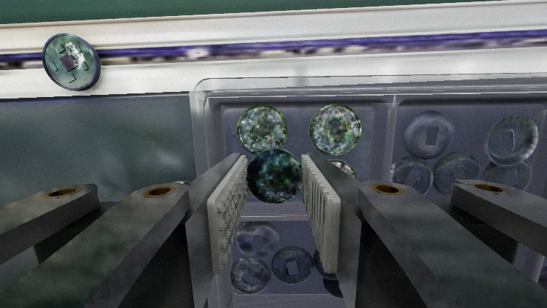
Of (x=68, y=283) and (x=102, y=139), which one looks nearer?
(x=68, y=283)

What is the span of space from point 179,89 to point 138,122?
0.033 m

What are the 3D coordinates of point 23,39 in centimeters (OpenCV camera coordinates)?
(-13.5, -6.2, 10.9)

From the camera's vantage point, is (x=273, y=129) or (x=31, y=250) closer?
(x=273, y=129)

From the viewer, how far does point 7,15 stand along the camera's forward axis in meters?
0.109

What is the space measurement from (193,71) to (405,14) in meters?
0.116

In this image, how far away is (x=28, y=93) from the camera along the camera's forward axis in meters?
0.115

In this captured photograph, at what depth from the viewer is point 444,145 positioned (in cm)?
11.4

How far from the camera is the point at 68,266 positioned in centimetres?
2.1

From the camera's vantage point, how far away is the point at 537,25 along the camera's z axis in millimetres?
106

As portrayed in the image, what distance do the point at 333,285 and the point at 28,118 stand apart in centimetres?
21.3

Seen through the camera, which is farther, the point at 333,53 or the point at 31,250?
the point at 31,250

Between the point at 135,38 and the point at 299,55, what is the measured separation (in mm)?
89

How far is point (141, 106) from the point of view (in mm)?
117

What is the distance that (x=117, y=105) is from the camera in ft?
0.385

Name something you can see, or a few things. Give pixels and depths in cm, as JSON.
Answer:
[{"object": "dark round disc", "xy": [454, 160], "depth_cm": 11.6}]

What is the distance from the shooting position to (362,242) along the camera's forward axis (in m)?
0.038

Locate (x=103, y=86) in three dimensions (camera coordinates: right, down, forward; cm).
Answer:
(-9.6, -3.8, 11.4)
